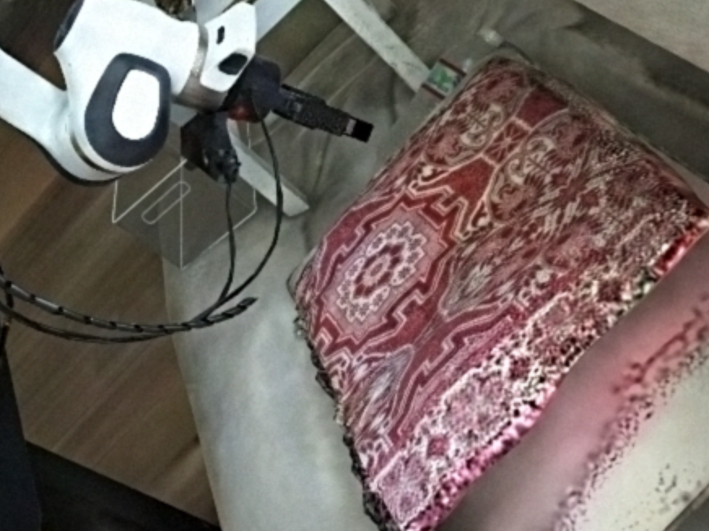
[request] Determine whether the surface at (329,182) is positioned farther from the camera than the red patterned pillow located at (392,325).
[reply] yep
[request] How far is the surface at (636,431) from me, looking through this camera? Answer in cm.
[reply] 72.1
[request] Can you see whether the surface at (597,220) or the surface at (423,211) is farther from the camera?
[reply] surface at (423,211)
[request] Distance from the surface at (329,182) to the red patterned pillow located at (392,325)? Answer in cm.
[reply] 41.7
